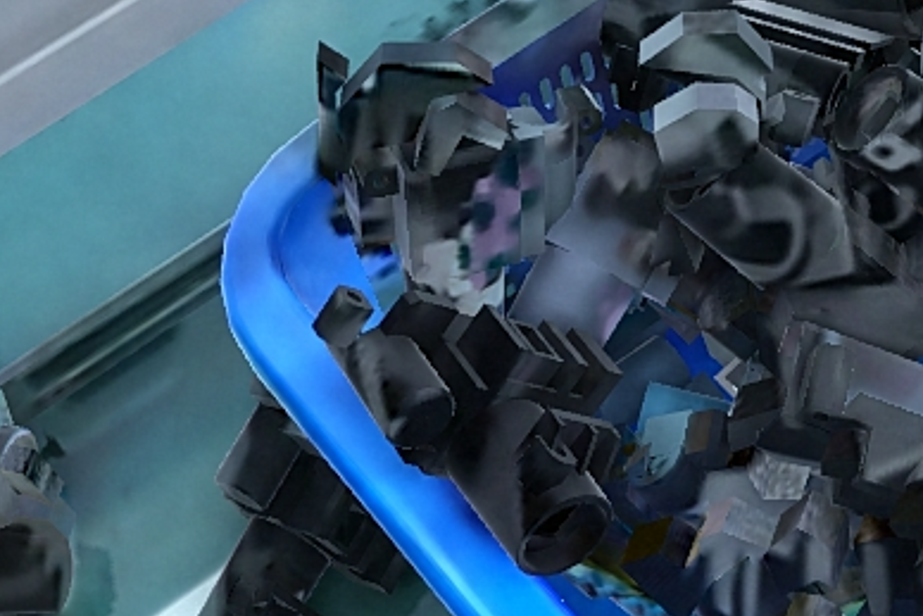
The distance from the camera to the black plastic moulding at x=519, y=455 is 15.0 in.
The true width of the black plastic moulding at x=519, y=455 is 1.9 in.
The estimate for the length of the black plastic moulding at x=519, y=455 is 2.7 in.
